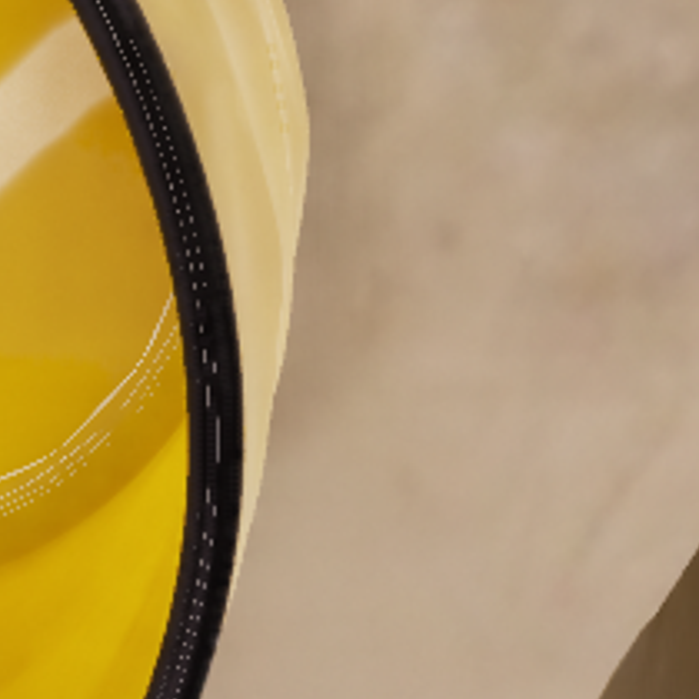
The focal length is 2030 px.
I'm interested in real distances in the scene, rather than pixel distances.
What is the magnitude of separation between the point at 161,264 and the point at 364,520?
32mm

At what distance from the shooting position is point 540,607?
0.625ft

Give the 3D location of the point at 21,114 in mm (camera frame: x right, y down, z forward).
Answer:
(-28, -20, 173)

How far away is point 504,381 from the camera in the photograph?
0.608ft

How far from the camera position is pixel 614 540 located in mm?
189

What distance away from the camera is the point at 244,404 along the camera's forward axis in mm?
98

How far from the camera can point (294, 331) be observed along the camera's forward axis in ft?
0.607

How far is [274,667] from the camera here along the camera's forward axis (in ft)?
0.635

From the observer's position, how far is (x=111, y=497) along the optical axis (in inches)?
6.94

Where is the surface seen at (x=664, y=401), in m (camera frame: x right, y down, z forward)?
(0.028, 0.005, 0.185)

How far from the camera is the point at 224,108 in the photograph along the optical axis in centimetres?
10.6

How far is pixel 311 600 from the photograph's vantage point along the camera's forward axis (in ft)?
0.628

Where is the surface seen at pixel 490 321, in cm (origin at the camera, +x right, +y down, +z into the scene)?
(1.3, -0.2, 18.4)
